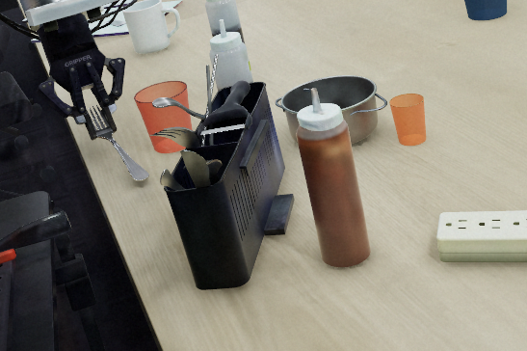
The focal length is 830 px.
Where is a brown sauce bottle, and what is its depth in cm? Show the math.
Location: (337, 198)
Opposite edges: (310, 198), (359, 189)
Size in pixels = √((359 − 310)² + (198 − 189)²) = 50 px
Actual size ≈ 4.6 cm
Distance from the camera = focal length × actual size / size in pixels = 830 × 4.6 / 50 = 76.4 cm
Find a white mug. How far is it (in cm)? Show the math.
Location: (137, 17)
Opposite edges: (129, 32), (180, 16)
Size in pixels = √((180 − 129)² + (32 − 16)²) = 53 px
Actual size ≈ 10.3 cm
Distance from the camera = focal length × actual size / size in pixels = 830 × 10.3 / 53 = 161.3 cm
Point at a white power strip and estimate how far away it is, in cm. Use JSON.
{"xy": [509, 229], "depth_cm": 73.6}
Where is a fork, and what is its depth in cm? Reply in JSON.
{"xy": [136, 175], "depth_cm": 105.7}
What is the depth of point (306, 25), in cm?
152.6
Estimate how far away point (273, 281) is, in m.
0.79
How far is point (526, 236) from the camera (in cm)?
71.9
